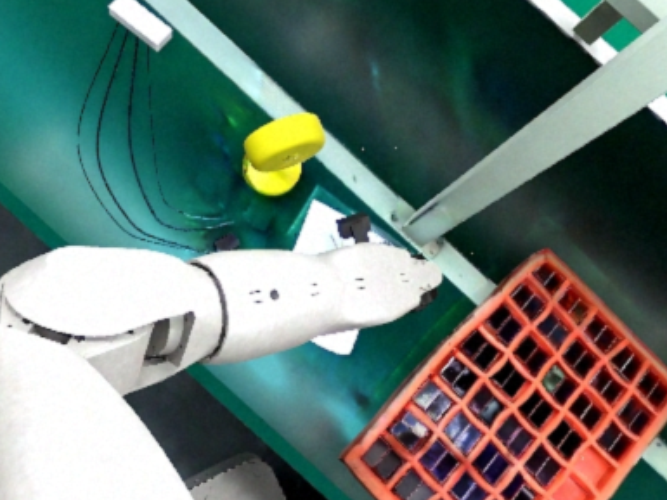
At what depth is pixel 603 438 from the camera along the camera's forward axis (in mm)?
1084

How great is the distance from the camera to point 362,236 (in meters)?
0.927

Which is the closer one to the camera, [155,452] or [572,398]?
[155,452]

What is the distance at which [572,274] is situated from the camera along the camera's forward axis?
1.120m

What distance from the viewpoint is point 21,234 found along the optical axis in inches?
67.11

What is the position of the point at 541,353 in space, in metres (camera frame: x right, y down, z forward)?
(0.339, 0.169, 1.090)

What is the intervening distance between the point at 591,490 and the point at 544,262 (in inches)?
14.43

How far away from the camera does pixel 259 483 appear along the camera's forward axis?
1472mm

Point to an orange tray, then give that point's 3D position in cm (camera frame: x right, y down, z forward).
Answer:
[582, 481], at (39.1, 36.4, 105.3)

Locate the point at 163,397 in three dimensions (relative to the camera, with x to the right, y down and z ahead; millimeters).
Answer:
(-440, 381, 1704)

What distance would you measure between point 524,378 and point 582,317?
0.500 ft

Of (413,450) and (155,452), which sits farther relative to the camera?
(413,450)

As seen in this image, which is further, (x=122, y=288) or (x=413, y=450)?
(x=413, y=450)

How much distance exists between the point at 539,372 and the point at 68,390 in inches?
33.61

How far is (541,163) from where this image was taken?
0.746 metres

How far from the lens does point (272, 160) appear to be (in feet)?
3.083

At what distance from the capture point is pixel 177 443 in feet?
5.539

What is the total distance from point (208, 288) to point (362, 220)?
0.407 m
